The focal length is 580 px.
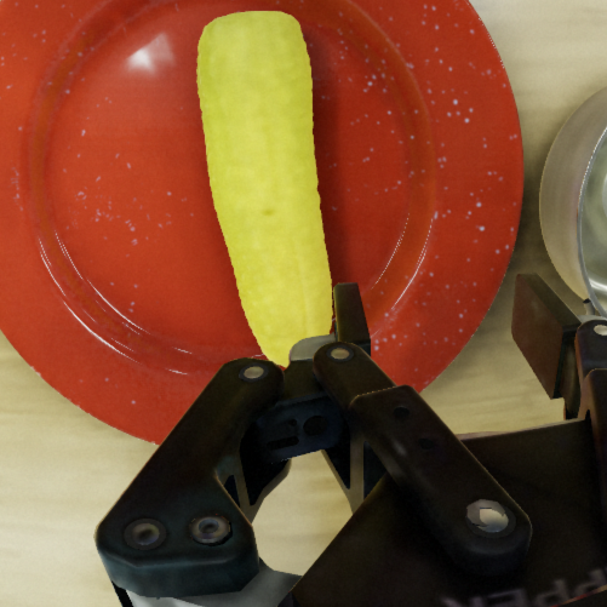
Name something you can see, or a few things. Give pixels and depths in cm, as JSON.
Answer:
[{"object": "yellow corn", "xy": [270, 274], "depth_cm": 22.4}]

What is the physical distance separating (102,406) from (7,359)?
0.07 metres

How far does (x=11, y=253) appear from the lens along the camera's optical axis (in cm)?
24.9

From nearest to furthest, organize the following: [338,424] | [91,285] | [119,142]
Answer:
[338,424]
[119,142]
[91,285]

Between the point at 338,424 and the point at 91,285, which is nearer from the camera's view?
the point at 338,424

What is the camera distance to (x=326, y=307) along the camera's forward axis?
24.0 cm

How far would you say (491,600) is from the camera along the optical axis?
0.07 meters

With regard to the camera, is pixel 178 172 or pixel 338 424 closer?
pixel 338 424

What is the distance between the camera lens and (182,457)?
96mm

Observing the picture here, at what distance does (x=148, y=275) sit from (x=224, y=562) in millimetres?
206

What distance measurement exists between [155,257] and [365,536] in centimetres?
20.5

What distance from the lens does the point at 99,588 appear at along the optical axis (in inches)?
13.52

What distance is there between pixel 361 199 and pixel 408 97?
5.0cm

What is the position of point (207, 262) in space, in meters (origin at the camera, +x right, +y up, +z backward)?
(-0.044, 0.018, -0.263)

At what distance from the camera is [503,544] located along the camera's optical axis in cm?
7.0

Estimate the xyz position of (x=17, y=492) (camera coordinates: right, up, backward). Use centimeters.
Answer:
(-17.4, -12.2, -31.9)

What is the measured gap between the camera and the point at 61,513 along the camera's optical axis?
0.32m

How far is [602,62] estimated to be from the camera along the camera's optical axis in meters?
0.23
